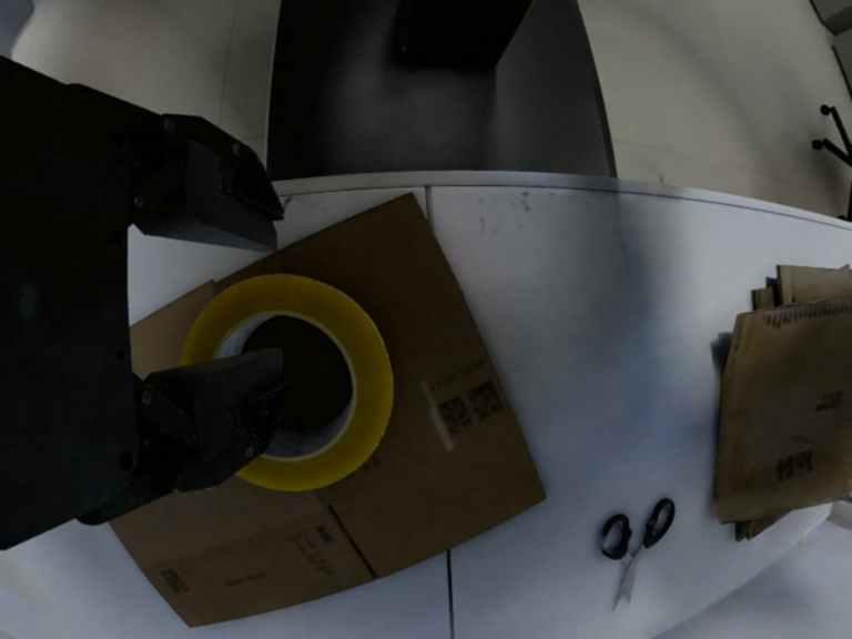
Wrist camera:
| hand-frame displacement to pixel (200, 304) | left: 2.9 in, then down: 0.1 in, then forward: 1.1 in |
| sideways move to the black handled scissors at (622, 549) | right: 9.6 in |
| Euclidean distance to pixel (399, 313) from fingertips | 3.2 in |
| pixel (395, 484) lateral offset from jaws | right: 2.0 in |
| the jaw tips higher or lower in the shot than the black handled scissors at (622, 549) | higher |
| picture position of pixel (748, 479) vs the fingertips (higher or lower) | lower |
